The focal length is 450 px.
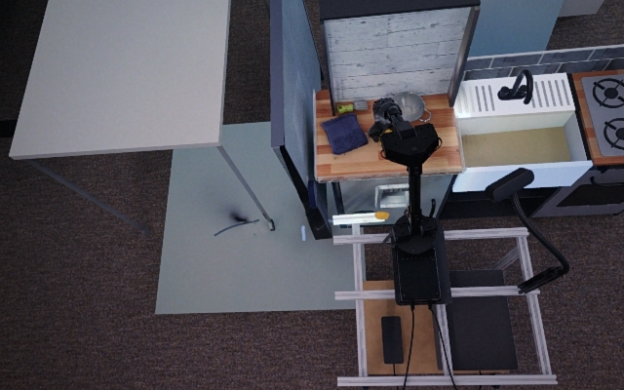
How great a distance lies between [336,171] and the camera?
1.25m

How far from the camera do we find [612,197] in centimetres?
146.4

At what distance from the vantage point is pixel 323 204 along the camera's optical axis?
155.7 cm

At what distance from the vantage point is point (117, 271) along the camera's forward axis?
1789mm

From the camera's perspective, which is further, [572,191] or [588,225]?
[588,225]

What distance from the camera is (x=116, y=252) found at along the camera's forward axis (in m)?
1.82

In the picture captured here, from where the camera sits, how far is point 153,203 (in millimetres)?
1878

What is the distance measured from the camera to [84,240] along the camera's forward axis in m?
1.85

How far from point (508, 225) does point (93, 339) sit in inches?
63.29

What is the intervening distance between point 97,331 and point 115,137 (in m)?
0.94

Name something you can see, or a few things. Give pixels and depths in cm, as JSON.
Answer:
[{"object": "silver metal container", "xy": [409, 108], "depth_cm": 129.4}, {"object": "purple cloth", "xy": [346, 130], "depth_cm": 129.0}]

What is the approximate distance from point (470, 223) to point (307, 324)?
0.71 meters

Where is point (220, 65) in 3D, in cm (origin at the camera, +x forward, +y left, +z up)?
(116.6, 23.5, 33.3)

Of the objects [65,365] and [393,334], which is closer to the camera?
[393,334]

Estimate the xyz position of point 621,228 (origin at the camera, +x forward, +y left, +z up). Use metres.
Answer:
(1.618, -1.106, -0.120)

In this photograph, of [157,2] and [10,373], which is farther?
[10,373]

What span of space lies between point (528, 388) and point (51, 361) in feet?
5.56

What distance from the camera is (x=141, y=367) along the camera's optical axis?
164.5cm
